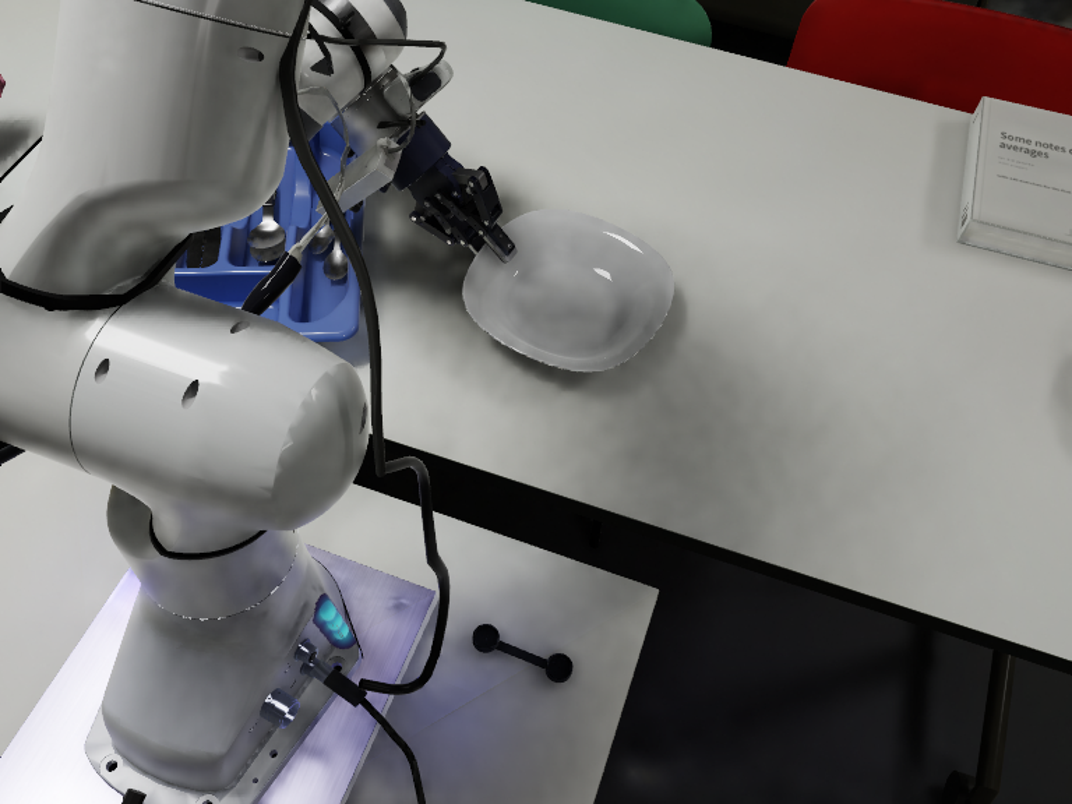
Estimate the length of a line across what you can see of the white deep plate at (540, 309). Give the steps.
Physical span ~ 21.2 cm
Edges: (483, 247), (655, 333)
Apparent span = sqrt((655 - 483)**2 + (333 - 247)**2) = 192 px
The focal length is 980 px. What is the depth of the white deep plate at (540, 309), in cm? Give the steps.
Depth = focal length * physical span / apparent span = 980 * 21.2 / 192 = 108.2 cm
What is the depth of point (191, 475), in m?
0.473
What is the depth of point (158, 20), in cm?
41.8
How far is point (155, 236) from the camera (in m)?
0.488
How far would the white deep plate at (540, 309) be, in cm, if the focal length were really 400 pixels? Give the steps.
Depth = focal length * physical span / apparent span = 400 * 21.2 / 192 = 44.2 cm
